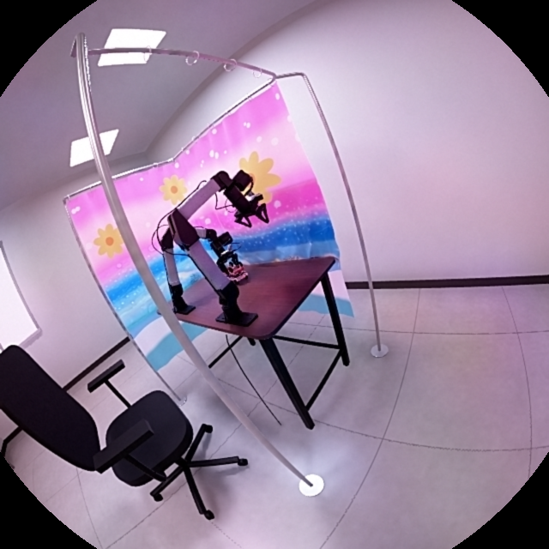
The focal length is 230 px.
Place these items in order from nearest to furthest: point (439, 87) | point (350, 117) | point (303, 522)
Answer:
point (303, 522), point (439, 87), point (350, 117)

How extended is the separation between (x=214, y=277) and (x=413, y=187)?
1.555 metres

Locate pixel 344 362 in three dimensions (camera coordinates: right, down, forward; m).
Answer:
(0.448, 0.564, 1.322)

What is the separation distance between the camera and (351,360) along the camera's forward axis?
1.359m

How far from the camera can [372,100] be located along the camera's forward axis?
120.5 centimetres

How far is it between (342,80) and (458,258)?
5.526ft

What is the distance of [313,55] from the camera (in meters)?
1.191

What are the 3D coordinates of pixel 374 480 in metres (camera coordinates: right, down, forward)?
(0.433, 0.894, 0.613)

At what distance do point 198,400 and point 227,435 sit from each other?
457 mm

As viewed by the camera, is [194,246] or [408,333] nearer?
[194,246]

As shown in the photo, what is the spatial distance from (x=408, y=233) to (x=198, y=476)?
2.233m

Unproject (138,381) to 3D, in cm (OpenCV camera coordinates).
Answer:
(-142.3, 111.8, 187.4)

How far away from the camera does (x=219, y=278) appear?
787 millimetres

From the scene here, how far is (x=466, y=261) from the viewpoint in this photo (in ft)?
4.459

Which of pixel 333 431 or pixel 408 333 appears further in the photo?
pixel 408 333

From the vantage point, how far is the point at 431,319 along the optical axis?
134.8 centimetres

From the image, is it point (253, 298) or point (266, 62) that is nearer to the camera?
point (253, 298)

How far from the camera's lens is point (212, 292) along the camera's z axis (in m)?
1.260

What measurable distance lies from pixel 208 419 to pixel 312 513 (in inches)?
36.38

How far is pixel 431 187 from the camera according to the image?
1302mm

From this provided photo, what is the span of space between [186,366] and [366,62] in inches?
118.64

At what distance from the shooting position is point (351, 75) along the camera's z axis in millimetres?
1167

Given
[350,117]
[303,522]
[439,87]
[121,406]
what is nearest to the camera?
[303,522]
